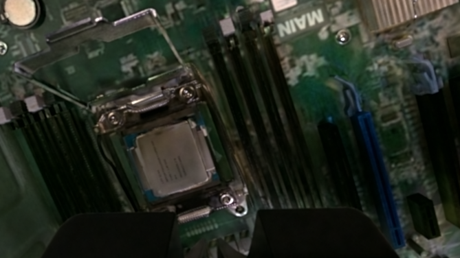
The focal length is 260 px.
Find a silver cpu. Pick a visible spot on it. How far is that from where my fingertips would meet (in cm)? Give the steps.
Where the fingertips would meet: pixel (211, 245), depth ≈ 14.7 cm
Silver cpu: pixel (166, 160), depth ≈ 16.0 cm
Forward = object depth - fingertip depth = 16.0 - 14.7 = 1.3 cm
Right of the fingertips ≈ -2.7 cm
Down from the fingertips ≈ -4.4 cm
Straight-line distance = sqrt(forward^2 + right^2 + down^2) = sqrt(1.3^2 + (-2.7)^2 + (-4.4)^2) = 5.3 cm
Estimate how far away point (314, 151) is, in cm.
16.5
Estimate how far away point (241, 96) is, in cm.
16.0
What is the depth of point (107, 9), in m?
0.15
